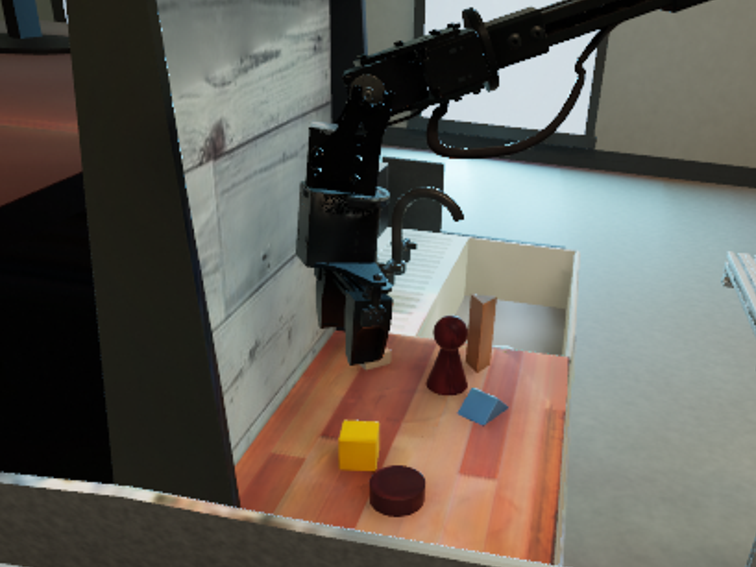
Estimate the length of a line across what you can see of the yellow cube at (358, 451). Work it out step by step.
True size ≈ 3.8 cm
Edge pixels: (358, 421), (358, 470)
Apparent size = 470 - 421 = 49 px
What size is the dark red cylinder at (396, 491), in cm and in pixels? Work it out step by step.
True size ≈ 3.9 cm
Edge pixels: (369, 491), (424, 491)
Apparent size = 424 - 369 = 55 px
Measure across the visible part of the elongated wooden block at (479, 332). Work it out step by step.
True size ≈ 7.8 cm
Edge pixels: (476, 372), (483, 295)
Apparent size = √((483 - 476)² + (372 - 295)²) = 77 px
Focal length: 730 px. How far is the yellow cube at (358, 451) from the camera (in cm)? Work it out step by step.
Depth = focal length × true size / apparent size = 730 × 3.8 / 49 = 56.6 cm
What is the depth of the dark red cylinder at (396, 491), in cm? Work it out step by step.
Depth = focal length × true size / apparent size = 730 × 3.9 / 55 = 51.8 cm
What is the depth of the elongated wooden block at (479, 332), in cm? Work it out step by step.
Depth = focal length × true size / apparent size = 730 × 7.8 / 77 = 73.9 cm
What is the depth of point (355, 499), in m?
0.536
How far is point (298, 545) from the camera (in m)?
0.252
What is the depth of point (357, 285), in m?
0.500
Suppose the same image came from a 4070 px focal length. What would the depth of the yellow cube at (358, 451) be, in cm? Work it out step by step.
Depth = focal length × true size / apparent size = 4070 × 3.8 / 49 = 315.6 cm
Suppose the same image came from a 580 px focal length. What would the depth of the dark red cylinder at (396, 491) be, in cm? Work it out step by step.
Depth = focal length × true size / apparent size = 580 × 3.9 / 55 = 41.1 cm
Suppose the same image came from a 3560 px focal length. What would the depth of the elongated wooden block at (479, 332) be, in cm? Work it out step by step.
Depth = focal length × true size / apparent size = 3560 × 7.8 / 77 = 360.6 cm
